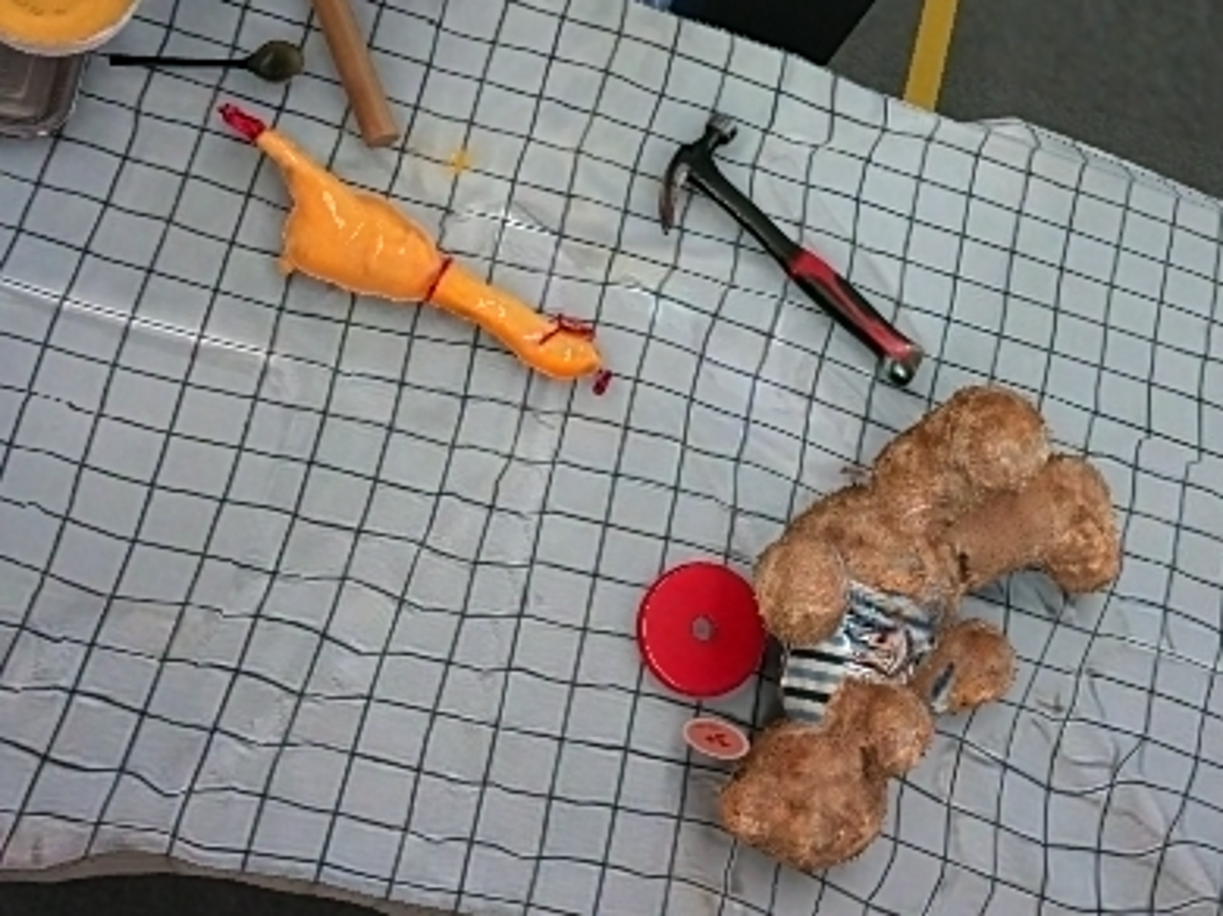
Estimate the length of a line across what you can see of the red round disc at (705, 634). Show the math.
Physical size ≈ 9.5 cm
Endpoints: (654, 583), (747, 677)
Size in pixels = √((747 − 654)² + (677 − 583)²) = 132 px
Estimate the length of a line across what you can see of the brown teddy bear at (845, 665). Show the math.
Physical size ≈ 31.9 cm
Endpoints: (724, 798), (1050, 444)
Size in pixels = √((1050 − 724)² + (798 − 444)²) = 481 px
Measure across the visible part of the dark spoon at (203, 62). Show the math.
Physical size ≈ 13.6 cm
Endpoints: (109, 62), (303, 62)
Size in pixels = 303 − 109 = 194 px
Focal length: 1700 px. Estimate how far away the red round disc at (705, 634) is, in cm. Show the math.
Depth = focal length × physical size / size in pixels = 1700 × 9.5 / 132 = 122.3 cm
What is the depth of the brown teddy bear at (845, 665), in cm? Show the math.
Depth = focal length × physical size / size in pixels = 1700 × 31.9 / 481 = 112.7 cm
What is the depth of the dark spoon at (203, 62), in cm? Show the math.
Depth = focal length × physical size / size in pixels = 1700 × 13.6 / 194 = 119.2 cm
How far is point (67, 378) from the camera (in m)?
1.155
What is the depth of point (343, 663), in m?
1.146
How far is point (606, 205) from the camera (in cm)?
132.6
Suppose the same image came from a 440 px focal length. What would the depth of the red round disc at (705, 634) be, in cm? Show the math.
Depth = focal length × physical size / size in pixels = 440 × 9.5 / 132 = 31.7 cm
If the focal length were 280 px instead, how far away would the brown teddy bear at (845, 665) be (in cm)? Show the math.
Depth = focal length × physical size / size in pixels = 280 × 31.9 / 481 = 18.6 cm
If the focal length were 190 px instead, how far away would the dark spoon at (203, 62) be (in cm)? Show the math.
Depth = focal length × physical size / size in pixels = 190 × 13.6 / 194 = 13.3 cm
